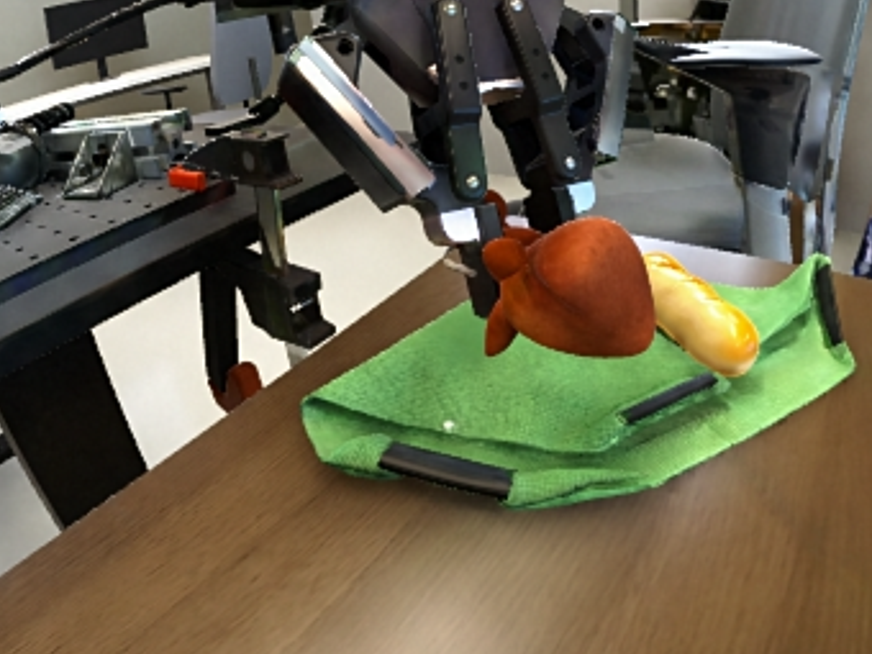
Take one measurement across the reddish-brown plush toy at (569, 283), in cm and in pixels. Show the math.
Real size ≈ 4.0 cm
Endpoints: (567, 353), (571, 220)
Size in the image = √((571 - 567)² + (353 - 220)²) = 133 px
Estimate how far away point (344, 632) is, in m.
0.16
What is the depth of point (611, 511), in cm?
19.4
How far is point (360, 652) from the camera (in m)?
0.15
